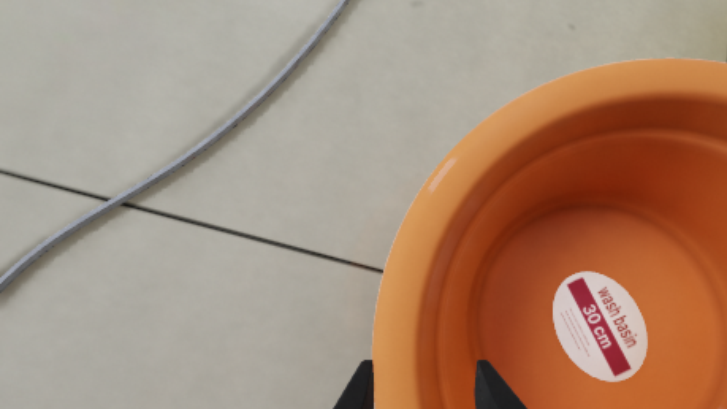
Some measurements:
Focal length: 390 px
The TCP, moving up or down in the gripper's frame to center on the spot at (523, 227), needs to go 5 cm down.
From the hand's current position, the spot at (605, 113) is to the right.
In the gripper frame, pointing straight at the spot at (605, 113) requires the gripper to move up.
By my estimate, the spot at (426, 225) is 19 cm from the camera.
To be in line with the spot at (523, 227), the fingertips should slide 8 cm right.
